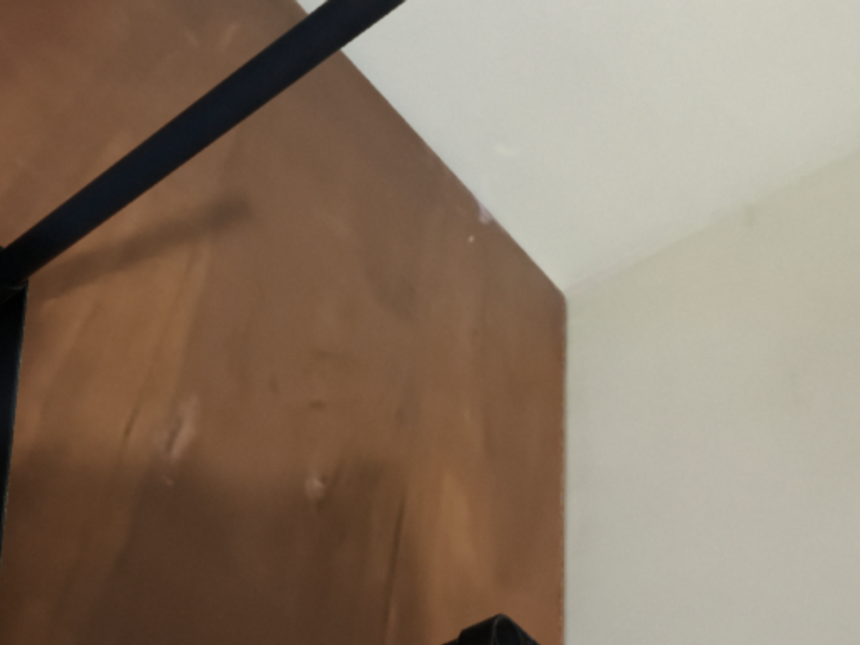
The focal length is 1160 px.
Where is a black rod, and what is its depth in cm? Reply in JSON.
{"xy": [74, 211], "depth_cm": 36.7}
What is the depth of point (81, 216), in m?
0.367
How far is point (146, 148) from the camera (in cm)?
35.0
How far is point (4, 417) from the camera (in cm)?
37.1
